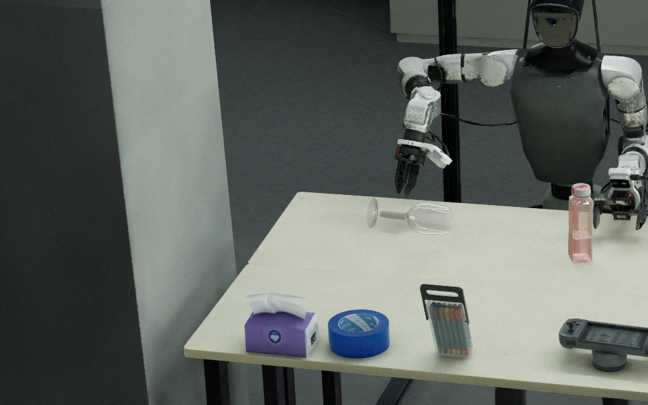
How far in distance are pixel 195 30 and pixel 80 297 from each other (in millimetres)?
618

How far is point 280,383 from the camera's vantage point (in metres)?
4.417

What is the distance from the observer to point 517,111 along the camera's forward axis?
15.015 ft

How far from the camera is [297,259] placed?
437.2cm

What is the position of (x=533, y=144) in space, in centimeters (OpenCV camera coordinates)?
(47.4, -13.1, 461.7)

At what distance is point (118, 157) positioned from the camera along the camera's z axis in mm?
3866

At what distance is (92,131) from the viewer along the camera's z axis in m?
3.860

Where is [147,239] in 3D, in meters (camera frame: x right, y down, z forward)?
(-0.348, 0.073, 4.018)

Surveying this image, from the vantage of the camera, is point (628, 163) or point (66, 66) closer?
point (66, 66)

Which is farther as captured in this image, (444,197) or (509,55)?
(444,197)

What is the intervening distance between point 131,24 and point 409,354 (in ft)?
2.713

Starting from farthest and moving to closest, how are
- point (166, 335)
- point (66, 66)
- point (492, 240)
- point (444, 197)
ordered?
point (444, 197)
point (492, 240)
point (166, 335)
point (66, 66)

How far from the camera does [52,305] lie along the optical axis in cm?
404.5

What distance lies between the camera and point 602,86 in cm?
453.2

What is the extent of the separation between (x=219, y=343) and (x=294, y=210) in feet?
2.157

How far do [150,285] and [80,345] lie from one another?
0.608 feet

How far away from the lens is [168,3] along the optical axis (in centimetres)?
407.1
